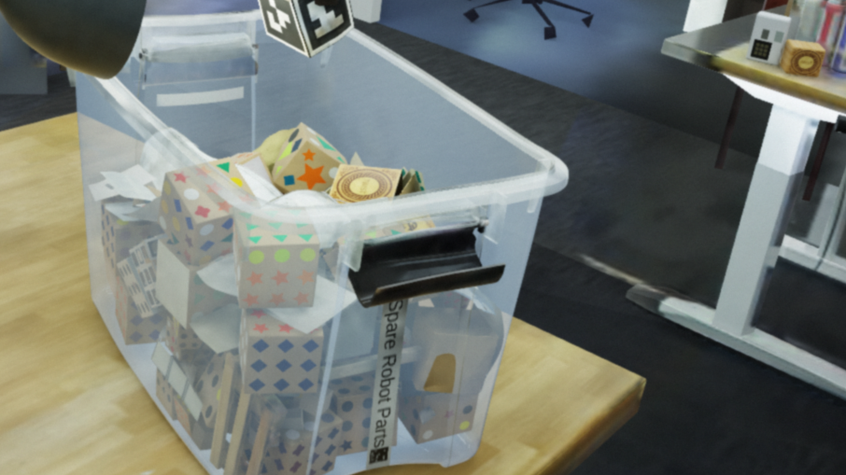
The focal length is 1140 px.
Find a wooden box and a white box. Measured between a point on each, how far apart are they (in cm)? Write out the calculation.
Wooden box: at (803, 60), depth ≈ 237.0 cm
White box: at (777, 25), depth ≈ 239.1 cm
Difference in the image plane ≈ 9.1 cm
Depth difference = 239.1 - 237.0 = 2.1 cm
Total distance = √(difference in the image plane² + depth difference²) = √(9.1² + 2.1²) = 9.3 cm
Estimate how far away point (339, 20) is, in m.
0.984
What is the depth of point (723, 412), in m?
2.506
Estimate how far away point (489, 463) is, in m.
1.034
